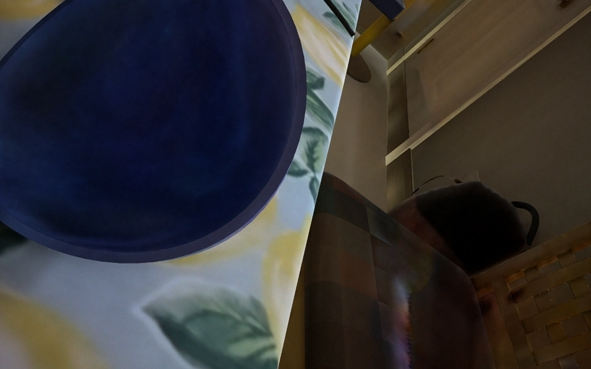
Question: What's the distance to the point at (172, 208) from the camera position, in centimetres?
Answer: 13.7 centimetres

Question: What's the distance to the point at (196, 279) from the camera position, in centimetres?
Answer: 15.6 centimetres

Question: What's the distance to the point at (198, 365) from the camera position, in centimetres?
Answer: 13.9 centimetres

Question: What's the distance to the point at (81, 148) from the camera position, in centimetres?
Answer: 14.6 centimetres

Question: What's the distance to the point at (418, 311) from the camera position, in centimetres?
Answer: 82.2 centimetres

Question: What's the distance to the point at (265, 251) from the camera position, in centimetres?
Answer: 18.4 centimetres

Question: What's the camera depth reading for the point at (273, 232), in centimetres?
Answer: 19.4 centimetres

